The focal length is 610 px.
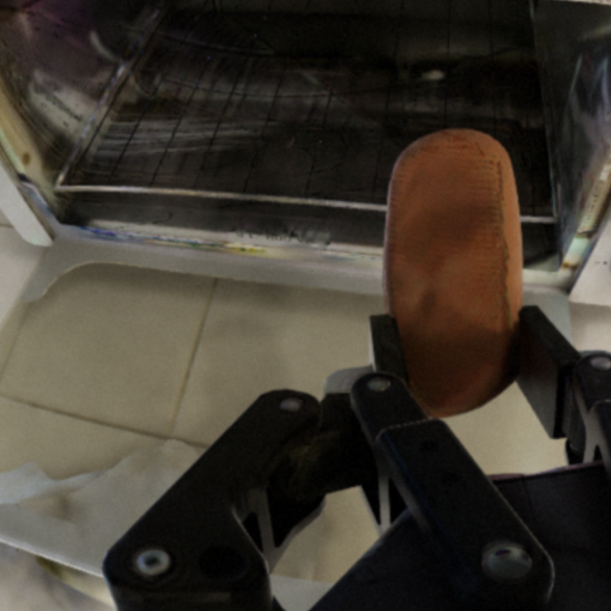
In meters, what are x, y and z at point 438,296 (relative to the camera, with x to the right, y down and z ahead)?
(0.035, -0.002, 0.156)

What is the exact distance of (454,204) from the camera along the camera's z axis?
0.158 meters

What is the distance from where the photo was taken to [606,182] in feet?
0.698

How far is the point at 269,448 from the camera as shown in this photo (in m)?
0.107

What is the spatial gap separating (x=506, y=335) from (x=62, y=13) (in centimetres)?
27.1

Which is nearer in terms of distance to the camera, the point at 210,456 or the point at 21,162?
the point at 210,456

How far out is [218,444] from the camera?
10.8 cm

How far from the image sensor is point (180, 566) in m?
0.079

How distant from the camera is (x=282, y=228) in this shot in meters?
0.300

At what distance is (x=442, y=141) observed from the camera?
0.530 feet

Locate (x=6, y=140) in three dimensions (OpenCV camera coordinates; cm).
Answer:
(-14.4, -7.5, 25.9)

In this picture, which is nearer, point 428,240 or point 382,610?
point 382,610

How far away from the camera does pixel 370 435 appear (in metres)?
0.108

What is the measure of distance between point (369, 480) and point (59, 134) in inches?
10.28

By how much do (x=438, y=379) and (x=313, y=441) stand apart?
0.051 meters

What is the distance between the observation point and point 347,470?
12.4 cm

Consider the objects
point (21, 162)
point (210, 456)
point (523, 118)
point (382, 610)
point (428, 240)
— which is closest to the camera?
point (382, 610)

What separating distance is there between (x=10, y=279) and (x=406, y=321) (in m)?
0.286

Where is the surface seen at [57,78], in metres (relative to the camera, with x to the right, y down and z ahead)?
(-0.133, -0.116, 0.286)

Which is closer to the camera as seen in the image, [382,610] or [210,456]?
[382,610]

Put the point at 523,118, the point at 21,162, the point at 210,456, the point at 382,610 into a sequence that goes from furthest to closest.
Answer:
the point at 523,118 > the point at 21,162 > the point at 210,456 > the point at 382,610

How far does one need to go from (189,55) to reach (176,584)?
0.373 metres

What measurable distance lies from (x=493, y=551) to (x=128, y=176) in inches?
11.99
